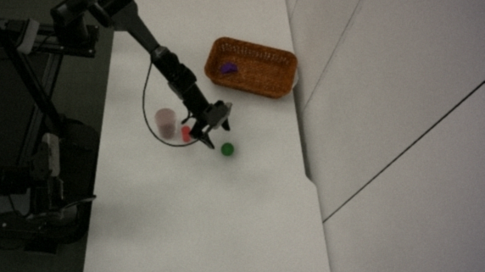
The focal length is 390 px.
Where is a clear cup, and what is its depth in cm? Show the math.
Position in the image: (166, 119)
Edges: (165, 108), (165, 139)
Apparent size = 139 − 108 = 31 px
True size ≈ 10.0 cm
Depth = focal length × true size ÷ apparent size = 390 × 10.0 ÷ 31 = 125.8 cm
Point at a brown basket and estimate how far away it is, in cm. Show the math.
Position in the image: (289, 69)
Edges: (208, 57), (294, 78)
Apparent size = √((294 − 208)² + (78 − 57)²) = 89 px
True size ≈ 29.8 cm
Depth = focal length × true size ÷ apparent size = 390 × 29.8 ÷ 89 = 130.6 cm
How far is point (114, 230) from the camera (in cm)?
108.8
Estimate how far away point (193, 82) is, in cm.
103.8
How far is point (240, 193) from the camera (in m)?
1.148
